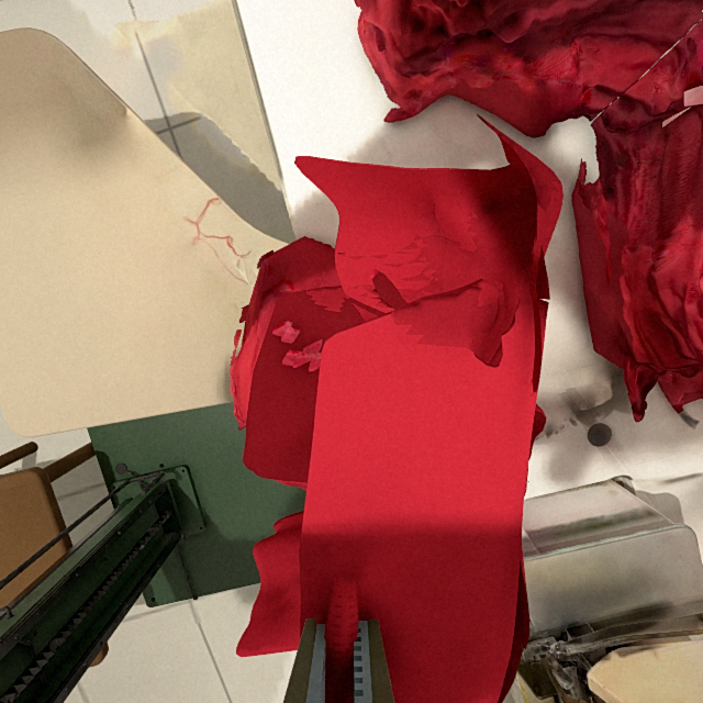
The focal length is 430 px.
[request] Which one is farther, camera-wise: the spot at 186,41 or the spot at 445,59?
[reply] spot at 186,41
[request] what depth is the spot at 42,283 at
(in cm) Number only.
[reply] 73.5
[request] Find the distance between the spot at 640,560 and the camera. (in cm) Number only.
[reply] 39.3
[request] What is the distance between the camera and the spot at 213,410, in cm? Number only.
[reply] 100.8
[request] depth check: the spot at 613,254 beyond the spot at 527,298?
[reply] yes
